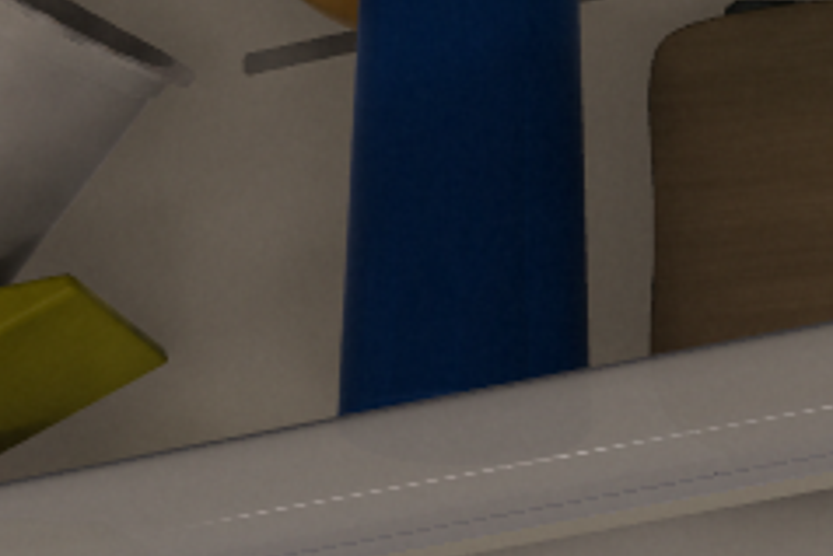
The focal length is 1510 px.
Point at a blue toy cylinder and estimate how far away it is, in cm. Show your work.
Location: (495, 106)
Edges: (350, 179), (584, 173)
Size in the image = sqrt((584 - 350)**2 + (179 - 173)**2) = 234 px
Actual size ~ 2.9 cm
Distance = focal length * actual size / size in the image = 1510 * 2.9 / 234 = 18.7 cm
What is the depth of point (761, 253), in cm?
19.2
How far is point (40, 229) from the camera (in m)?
0.206
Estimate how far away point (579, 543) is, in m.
0.193
